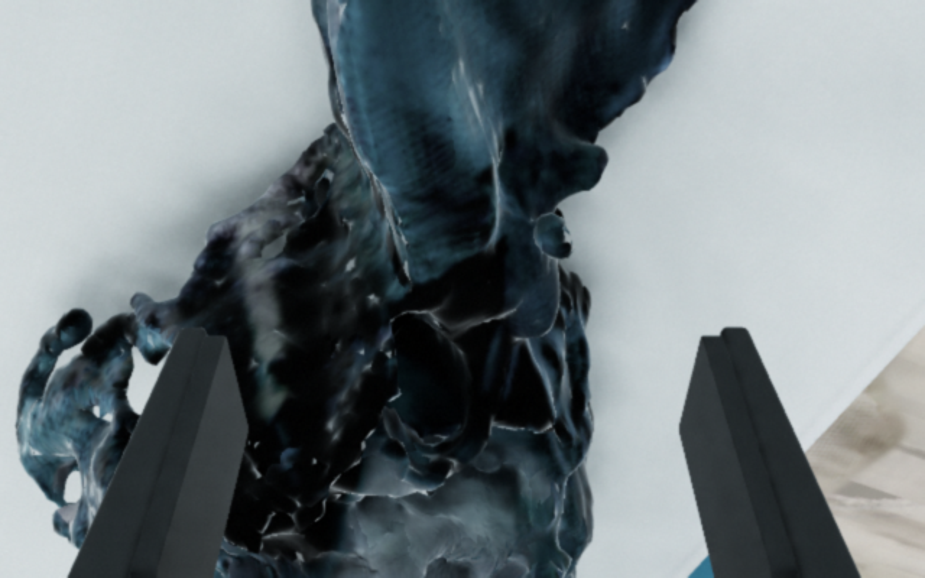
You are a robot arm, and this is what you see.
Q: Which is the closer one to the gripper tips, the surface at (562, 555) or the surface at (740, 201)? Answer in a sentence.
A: I'd say the surface at (562, 555).
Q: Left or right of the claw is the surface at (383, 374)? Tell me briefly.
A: My answer: left.
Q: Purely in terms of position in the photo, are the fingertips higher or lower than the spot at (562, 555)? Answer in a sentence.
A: The fingertips are higher in the photo.
